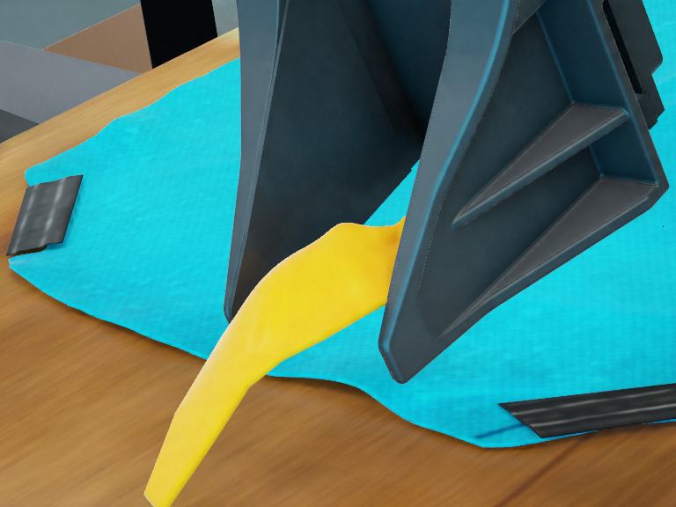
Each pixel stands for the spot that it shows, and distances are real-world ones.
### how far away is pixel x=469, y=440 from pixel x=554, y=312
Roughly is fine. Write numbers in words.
Three inches.

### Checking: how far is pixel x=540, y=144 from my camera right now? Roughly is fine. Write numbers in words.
Twenty-four inches.

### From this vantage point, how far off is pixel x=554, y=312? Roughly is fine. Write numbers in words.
Twenty-eight inches.

